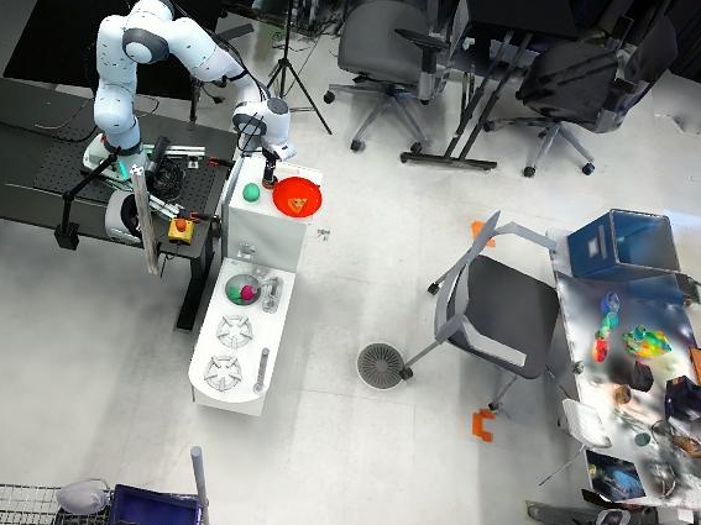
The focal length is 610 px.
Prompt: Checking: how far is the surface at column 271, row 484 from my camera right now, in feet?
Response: In this image, the depth of the surface at column 271, row 484 is roughly 8.3 ft.

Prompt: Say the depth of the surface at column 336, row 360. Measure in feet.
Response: The distance between the lens and the surface at column 336, row 360 is 9.3 ft.

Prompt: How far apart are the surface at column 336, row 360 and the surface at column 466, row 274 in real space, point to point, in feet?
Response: The distance from the surface at column 336, row 360 to the surface at column 466, row 274 is 2.9 ft.

